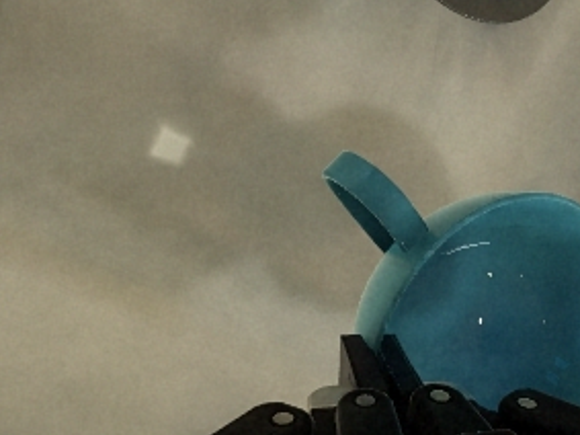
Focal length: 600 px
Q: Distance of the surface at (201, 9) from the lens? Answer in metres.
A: 0.271 m
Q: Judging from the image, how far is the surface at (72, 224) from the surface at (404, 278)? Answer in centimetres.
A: 17.7 cm
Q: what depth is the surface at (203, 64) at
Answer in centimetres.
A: 27.7 cm
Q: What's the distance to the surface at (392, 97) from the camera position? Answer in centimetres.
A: 30.2 cm
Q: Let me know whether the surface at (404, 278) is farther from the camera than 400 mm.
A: no
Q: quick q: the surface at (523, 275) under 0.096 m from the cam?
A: no
